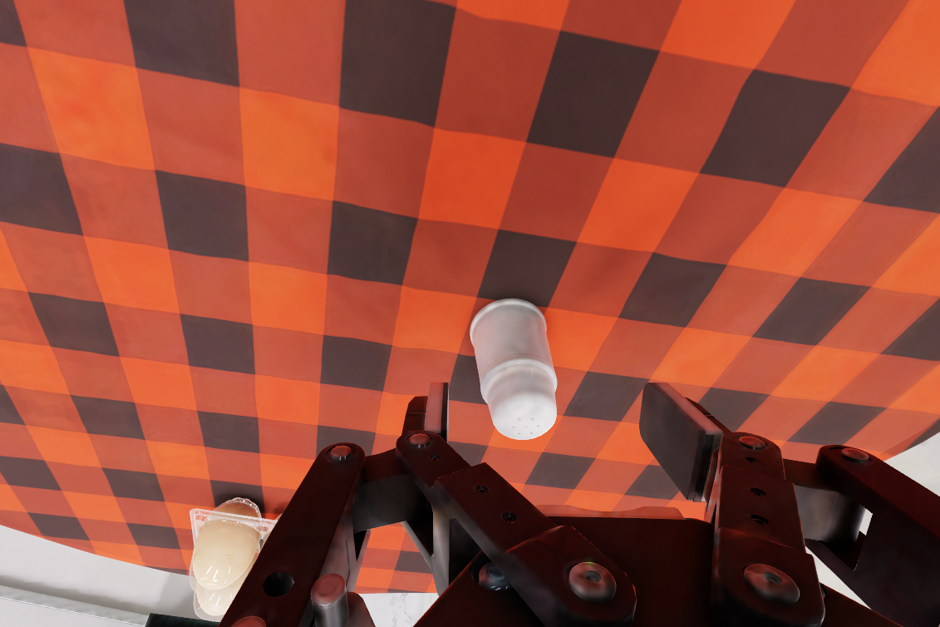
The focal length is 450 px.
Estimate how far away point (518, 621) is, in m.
0.07
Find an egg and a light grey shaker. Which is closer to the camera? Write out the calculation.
Egg: at (220, 540), depth ≈ 32.3 cm
Light grey shaker: at (516, 329), depth ≈ 22.2 cm
Compare the depths: 22.2 < 32.3
Closer to the camera: light grey shaker
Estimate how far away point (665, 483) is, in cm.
34.3
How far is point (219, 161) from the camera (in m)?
0.20
